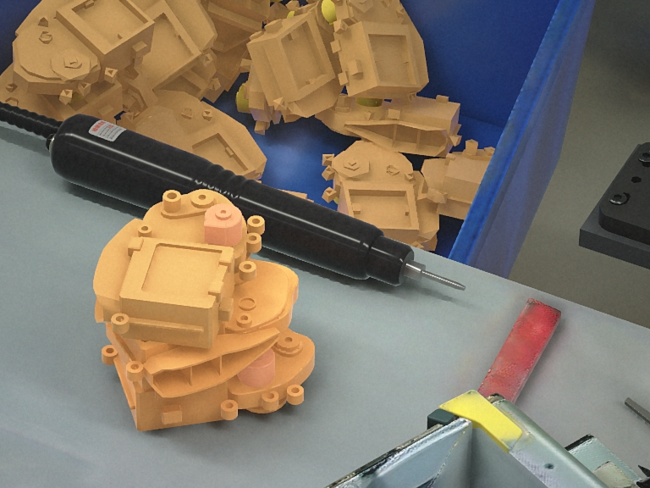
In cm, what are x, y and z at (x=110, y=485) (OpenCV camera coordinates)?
(-10.5, 11.8, 159.8)

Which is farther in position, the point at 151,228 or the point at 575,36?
the point at 575,36

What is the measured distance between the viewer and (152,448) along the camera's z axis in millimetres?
1617

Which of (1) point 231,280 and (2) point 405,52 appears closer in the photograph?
(1) point 231,280

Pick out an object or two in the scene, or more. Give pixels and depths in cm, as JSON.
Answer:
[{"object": "black electric screwdriver", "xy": [92, 145], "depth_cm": 173.7}, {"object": "red rectangular bar", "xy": [512, 375], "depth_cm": 164.9}]

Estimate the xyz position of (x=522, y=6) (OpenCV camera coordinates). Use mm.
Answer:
(132, -159, 2178)

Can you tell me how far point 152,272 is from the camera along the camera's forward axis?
1.589 m

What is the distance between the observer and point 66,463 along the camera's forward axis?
1609mm

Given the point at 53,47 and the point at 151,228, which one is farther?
the point at 53,47

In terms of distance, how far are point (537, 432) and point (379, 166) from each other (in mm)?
761

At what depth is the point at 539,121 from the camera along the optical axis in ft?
6.604

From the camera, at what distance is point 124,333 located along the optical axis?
1.588 m

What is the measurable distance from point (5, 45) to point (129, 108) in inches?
3.61

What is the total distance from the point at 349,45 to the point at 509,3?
0.364 ft

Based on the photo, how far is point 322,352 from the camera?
167.0 centimetres

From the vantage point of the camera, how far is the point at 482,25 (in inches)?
86.73

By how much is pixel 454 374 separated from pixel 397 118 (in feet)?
1.800

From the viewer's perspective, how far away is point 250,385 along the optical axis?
5.324 feet
